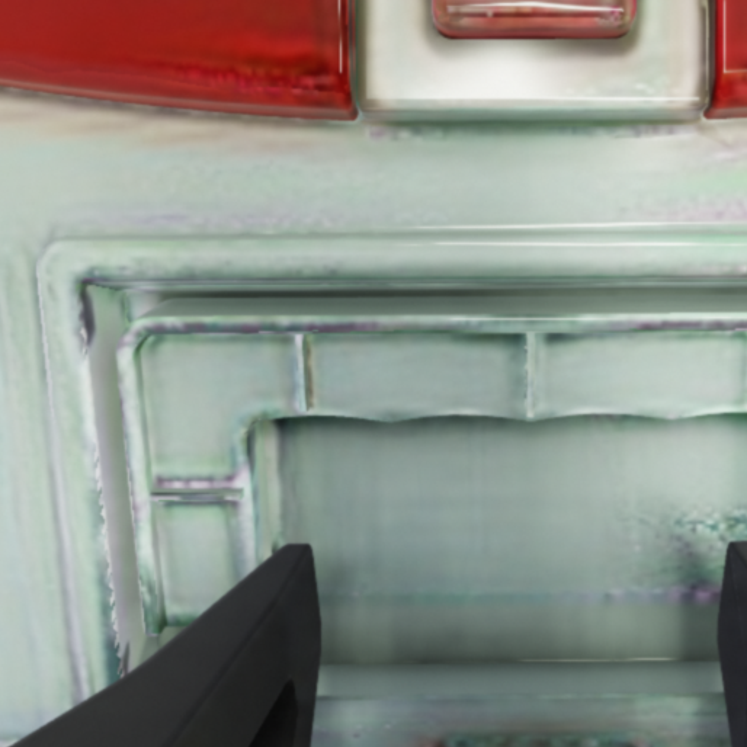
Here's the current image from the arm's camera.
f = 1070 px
Lining up with the spot at 76,253 — what's the left/right and up/down move for the gripper? Roughly is fine. Reply in plain English.
Answer:
2 inches to the left and 1 inch up in the tool frame.
From where the fingers are now, what move reaches the spot at 249,13? Give all three directions. Roughly is fine. Use a full sentence.
Answer:
Shift 1 inch to the left, 2 inches up and 1 inch forward.
How much reach is still needed along the approach axis to get level with the spot at 574,484? Roughly is fine. Tell me briefly.
Answer:
Looks like 1 inch.
